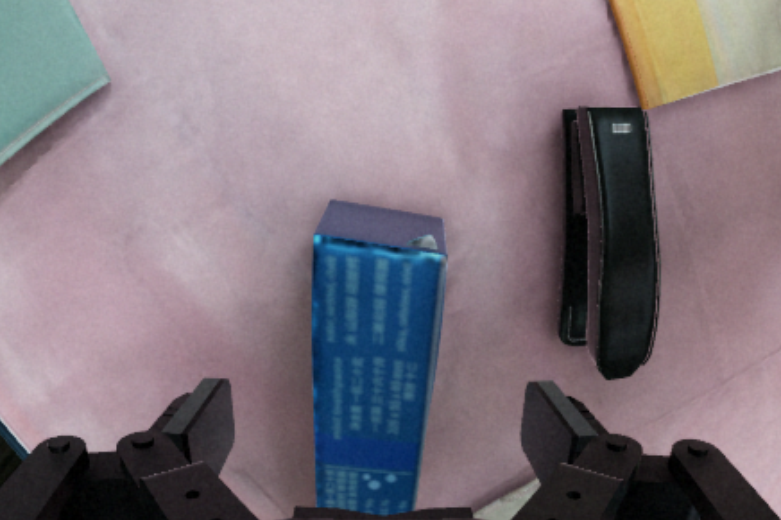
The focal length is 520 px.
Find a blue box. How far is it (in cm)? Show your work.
Location: (378, 293)
Endpoints: (312, 353), (436, 364)
Apparent size = √((436 − 312)² + (364 − 353)²) = 124 px
True size ≈ 5.2 cm
Distance from the camera = focal length × true size ÷ apparent size = 520 × 5.2 ÷ 124 = 21.8 cm
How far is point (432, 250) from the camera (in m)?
0.199
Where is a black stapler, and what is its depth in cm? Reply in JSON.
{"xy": [600, 146], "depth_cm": 19.4}
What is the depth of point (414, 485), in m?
0.236
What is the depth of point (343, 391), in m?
0.217
